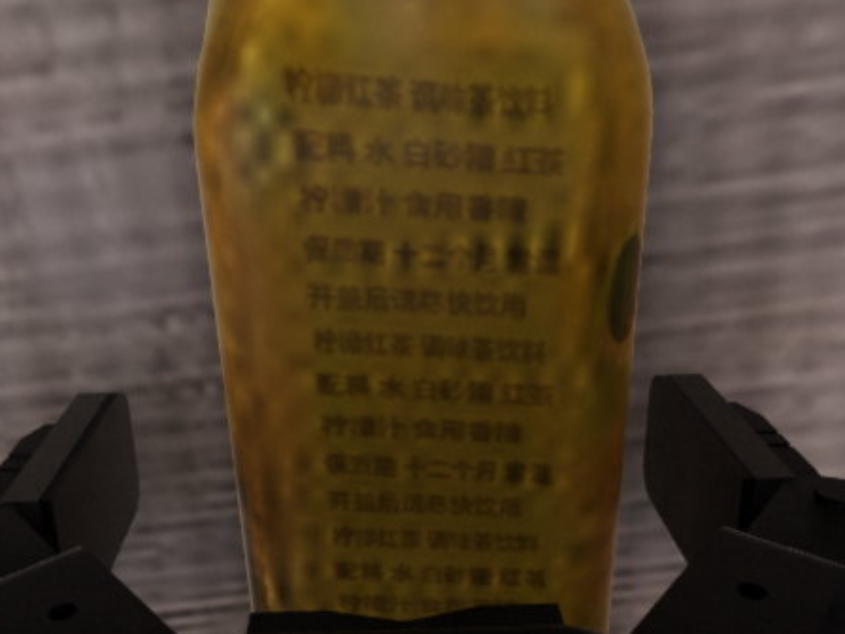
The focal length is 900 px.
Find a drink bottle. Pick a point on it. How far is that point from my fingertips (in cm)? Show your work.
Where the fingertips would meet: pixel (388, 420), depth: about 15.5 cm
Drink bottle: pixel (453, 197), depth: about 10.7 cm
Ahead = object depth - fingertip depth = 10.7 - 15.5 = -4.8 cm
Right of the fingertips: about 0.7 cm
Down from the fingertips: about -3.1 cm
Straight-line distance = sqrt(ahead^2 + right^2 + down^2) = sqrt((-4.8)^2 + 0.7^2 + (-3.1)^2) = 5.8 cm
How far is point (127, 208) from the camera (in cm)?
16.7
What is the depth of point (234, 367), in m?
0.120
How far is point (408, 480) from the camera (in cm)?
12.3
